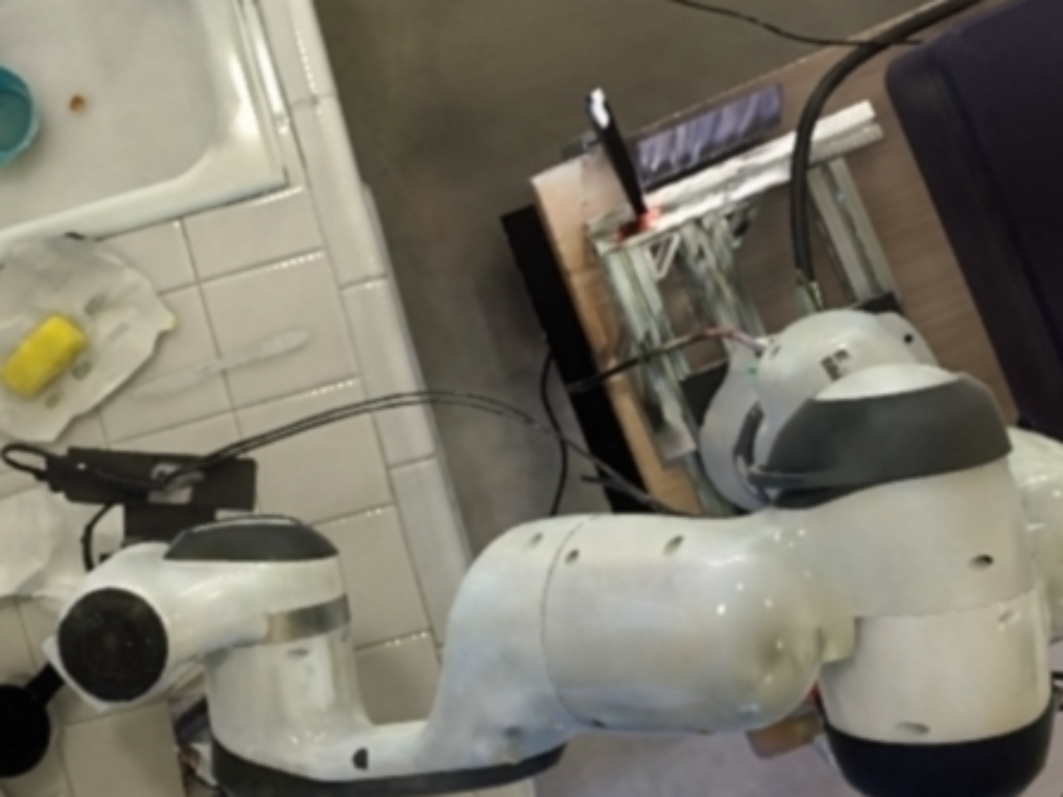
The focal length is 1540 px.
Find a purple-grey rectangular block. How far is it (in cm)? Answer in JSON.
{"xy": [720, 134], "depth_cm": 138.1}
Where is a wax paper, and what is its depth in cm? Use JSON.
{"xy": [72, 259], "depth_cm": 129.1}
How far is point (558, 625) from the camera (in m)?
0.742
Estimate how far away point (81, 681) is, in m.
0.910
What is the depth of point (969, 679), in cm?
70.3
